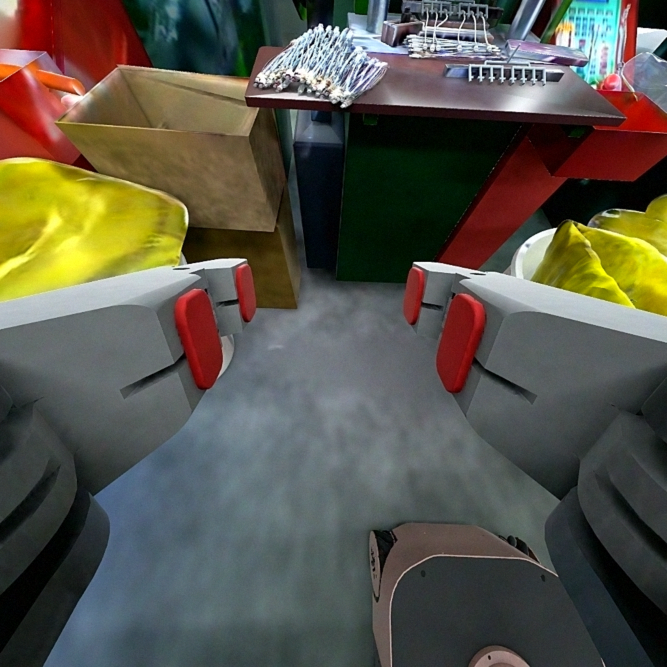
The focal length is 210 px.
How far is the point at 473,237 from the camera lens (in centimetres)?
86.9

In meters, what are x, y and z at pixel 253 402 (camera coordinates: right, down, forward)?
(-0.343, 0.298, 0.894)

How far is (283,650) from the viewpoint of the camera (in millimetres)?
618

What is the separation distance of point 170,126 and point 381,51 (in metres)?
0.605

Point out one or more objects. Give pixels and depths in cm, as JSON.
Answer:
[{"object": "open carton", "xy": [210, 145], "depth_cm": 43.0}]

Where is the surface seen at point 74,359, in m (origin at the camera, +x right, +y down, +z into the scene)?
(-0.046, 0.005, 0.037)

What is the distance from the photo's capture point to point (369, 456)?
830 mm

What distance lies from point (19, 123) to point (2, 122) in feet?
0.101

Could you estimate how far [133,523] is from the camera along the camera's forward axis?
28.36 inches

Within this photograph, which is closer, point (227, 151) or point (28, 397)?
point (28, 397)

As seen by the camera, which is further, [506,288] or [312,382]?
[312,382]

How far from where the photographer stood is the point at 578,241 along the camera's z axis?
1.573 ft

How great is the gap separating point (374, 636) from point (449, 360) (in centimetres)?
98.9

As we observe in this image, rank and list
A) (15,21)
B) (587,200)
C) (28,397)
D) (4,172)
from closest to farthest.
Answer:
(28,397)
(4,172)
(15,21)
(587,200)

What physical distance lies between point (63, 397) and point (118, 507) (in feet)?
3.829

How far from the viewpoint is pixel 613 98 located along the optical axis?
0.498 metres

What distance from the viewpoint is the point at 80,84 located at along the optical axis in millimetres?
454

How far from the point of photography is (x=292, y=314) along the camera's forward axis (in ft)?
3.525
